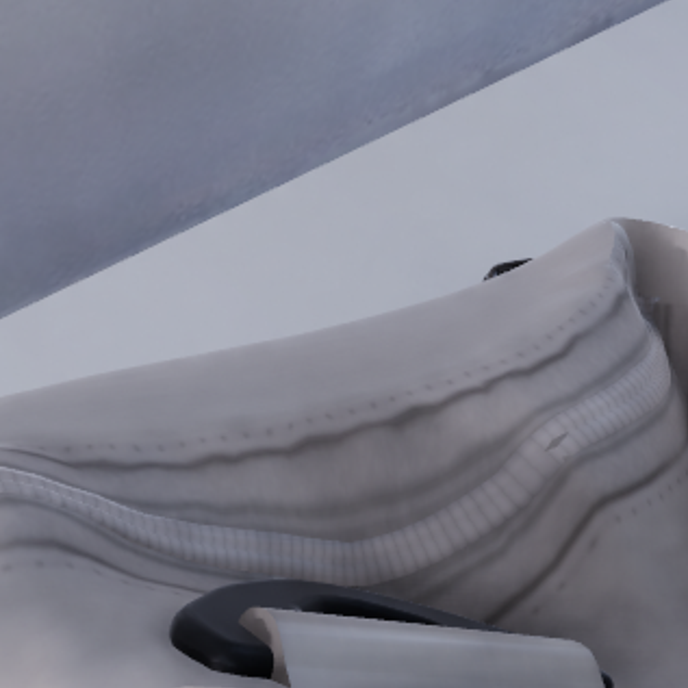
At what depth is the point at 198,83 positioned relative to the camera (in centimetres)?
41.2

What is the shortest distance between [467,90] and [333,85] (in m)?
0.069

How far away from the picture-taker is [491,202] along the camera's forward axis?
0.401m

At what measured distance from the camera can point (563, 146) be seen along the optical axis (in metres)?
0.416

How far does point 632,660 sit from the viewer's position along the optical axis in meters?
0.141

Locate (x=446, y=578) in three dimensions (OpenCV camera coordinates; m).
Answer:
(0.012, 0.028, 0.148)

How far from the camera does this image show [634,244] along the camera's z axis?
7.86 inches

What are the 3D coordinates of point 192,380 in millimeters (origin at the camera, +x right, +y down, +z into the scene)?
(-20, 5, 168)

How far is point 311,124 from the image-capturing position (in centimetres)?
45.7

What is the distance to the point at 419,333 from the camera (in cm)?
17.9

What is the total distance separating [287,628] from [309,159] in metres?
0.375

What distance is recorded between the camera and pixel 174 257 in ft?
1.269

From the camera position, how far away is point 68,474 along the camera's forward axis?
0.449 ft

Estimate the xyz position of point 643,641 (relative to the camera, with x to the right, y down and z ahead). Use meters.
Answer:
(0.035, 0.035, 0.143)
